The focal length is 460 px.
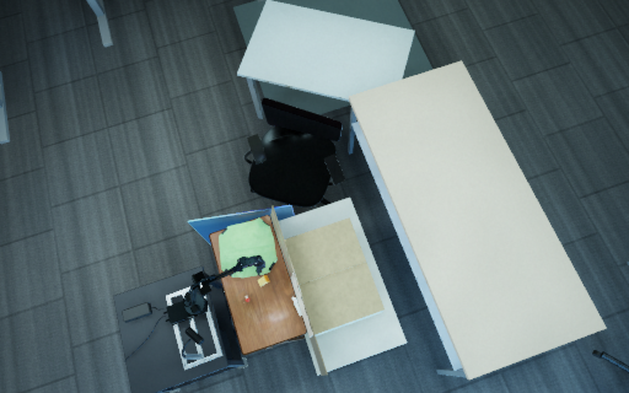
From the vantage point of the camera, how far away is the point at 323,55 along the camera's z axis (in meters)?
2.90

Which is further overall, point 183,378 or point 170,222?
point 170,222

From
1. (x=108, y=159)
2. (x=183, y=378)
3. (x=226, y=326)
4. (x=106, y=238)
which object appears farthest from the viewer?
(x=108, y=159)

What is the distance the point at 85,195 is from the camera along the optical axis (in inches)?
129.66

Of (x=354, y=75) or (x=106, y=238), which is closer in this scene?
(x=354, y=75)

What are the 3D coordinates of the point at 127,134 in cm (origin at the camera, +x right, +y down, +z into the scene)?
(-140.3, -46.5, 345.1)

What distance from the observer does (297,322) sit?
2.27 meters

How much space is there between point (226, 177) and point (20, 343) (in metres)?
1.70

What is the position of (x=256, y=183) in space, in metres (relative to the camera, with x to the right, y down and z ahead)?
(-0.356, -0.079, 2.807)

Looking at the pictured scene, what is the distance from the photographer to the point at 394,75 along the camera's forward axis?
111.46 inches

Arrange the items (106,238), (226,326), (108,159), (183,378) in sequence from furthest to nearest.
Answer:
(108,159) > (106,238) > (226,326) > (183,378)

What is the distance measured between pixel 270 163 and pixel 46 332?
1.83m

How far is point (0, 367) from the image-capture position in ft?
9.56

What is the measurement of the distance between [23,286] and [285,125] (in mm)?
2061

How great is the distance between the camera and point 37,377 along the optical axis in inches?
113.66

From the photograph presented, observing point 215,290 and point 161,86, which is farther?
point 161,86

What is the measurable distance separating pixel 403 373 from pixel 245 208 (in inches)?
58.87

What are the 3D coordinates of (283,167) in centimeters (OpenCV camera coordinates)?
(-19.3, -17.8, 283.6)

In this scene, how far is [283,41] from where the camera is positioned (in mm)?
2945

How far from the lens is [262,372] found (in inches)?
112.35

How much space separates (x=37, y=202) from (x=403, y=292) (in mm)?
2639

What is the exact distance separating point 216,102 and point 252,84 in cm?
60.4

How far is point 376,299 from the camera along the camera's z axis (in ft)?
7.45
